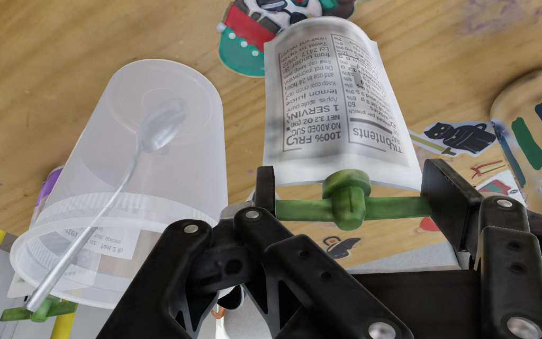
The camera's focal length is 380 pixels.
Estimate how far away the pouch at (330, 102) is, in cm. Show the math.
Physical size: about 7.0 cm
Edges: (265, 102), (398, 103)
Size in the image = sqrt((398 - 265)^2 + (103 - 102)^2) = 133 px
Distance from the camera = focal length * physical size / size in the image = 380 * 7.0 / 133 = 20.0 cm
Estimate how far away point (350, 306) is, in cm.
7.5
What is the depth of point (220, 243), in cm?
11.4
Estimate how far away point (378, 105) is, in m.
0.187
